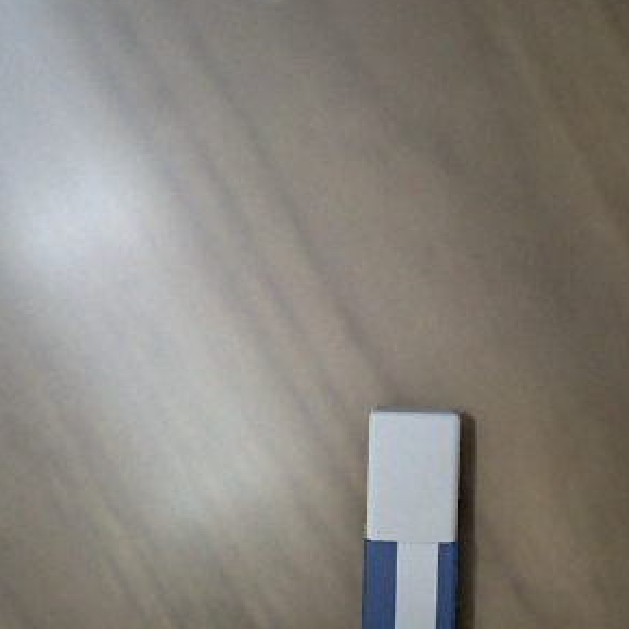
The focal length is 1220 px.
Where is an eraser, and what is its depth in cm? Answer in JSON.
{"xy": [426, 452], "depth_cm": 15.9}
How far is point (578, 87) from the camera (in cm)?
16.1
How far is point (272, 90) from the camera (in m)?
0.16
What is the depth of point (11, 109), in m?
0.16
